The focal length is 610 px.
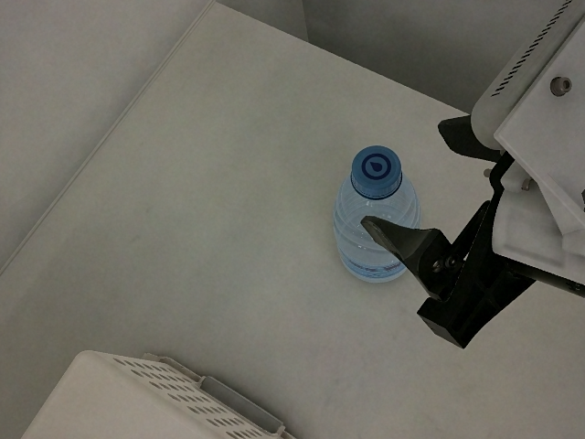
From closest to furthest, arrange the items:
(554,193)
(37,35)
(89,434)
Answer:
(554,193), (89,434), (37,35)

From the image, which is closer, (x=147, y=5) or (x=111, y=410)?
(x=111, y=410)

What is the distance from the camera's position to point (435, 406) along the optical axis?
0.48 meters

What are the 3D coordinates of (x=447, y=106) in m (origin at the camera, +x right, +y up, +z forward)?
(0.144, 0.105, 0.570)

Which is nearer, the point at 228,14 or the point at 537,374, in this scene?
the point at 537,374

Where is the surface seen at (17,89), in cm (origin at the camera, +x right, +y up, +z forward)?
(-21.6, 10.2, 48.3)

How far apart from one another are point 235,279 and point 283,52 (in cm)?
23.7

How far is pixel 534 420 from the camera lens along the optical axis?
1.526 ft

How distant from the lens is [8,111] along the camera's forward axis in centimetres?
48.5

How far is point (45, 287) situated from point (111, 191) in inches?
4.18

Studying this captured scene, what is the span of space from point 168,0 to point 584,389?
1.630 feet

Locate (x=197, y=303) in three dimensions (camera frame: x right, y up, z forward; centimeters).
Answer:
(-8.2, -7.3, 53.3)

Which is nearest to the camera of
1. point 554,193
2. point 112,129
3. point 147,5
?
point 554,193

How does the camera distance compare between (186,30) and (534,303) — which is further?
(186,30)

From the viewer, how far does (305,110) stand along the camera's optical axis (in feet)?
1.93

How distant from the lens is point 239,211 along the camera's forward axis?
559 mm

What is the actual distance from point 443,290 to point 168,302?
1.017 feet

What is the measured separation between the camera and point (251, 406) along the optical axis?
479 mm

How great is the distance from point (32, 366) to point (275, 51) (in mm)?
372

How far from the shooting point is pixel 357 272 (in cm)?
49.4

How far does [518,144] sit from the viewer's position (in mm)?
213

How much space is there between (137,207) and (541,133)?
42.7 centimetres

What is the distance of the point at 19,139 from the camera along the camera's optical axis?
509 mm
